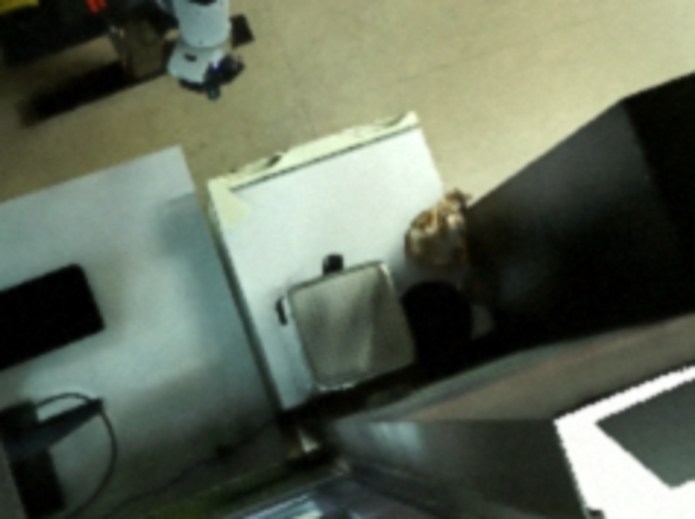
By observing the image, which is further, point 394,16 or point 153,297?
point 394,16

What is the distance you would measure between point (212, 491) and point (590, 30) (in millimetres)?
1843

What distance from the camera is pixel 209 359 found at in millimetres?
3123

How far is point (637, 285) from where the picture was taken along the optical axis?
2167 mm

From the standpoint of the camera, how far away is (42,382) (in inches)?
121.22

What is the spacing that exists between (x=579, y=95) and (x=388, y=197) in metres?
1.159

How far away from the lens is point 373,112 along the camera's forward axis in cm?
394.0

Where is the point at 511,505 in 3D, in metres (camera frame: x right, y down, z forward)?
(0.169, 0.253, 1.480)

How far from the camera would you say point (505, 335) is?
3.088m

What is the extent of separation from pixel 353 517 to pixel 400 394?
2.124 ft

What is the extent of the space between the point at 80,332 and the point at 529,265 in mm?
989

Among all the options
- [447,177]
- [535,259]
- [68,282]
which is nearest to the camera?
[535,259]

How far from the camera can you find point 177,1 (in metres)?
2.345

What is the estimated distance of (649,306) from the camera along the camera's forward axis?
2.151 metres

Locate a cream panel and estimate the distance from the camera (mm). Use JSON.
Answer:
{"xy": [282, 162], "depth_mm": 3052}

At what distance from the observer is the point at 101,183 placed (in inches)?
123.31

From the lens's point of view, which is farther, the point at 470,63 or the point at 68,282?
the point at 470,63

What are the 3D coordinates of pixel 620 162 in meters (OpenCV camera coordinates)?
(0.396, -0.140, 2.046)

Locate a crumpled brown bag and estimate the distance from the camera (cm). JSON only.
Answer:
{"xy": [447, 233], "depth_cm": 301.1}
